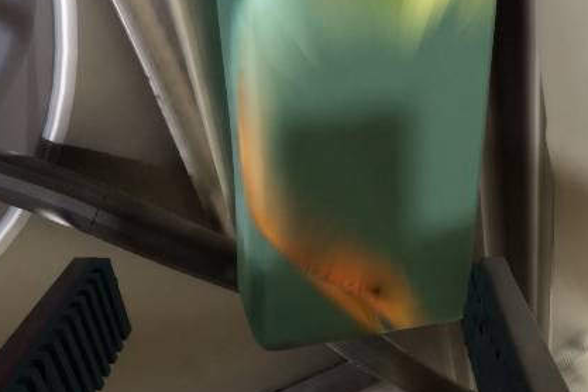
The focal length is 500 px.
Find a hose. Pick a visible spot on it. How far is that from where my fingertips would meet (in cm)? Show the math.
Where the fingertips would meet: at (291, 295), depth ≈ 12.9 cm
Hose: at (44, 189), depth ≈ 15.8 cm
Forward = object depth - fingertip depth = 15.8 - 12.9 = 2.9 cm
Right of the fingertips ≈ -8.1 cm
Down from the fingertips ≈ -2.9 cm
Total distance = sqrt(forward^2 + right^2 + down^2) = sqrt(2.9^2 + (-8.1)^2 + (-2.9)^2) = 9.1 cm
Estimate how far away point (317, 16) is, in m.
0.097
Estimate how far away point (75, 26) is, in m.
0.160
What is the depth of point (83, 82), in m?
0.169
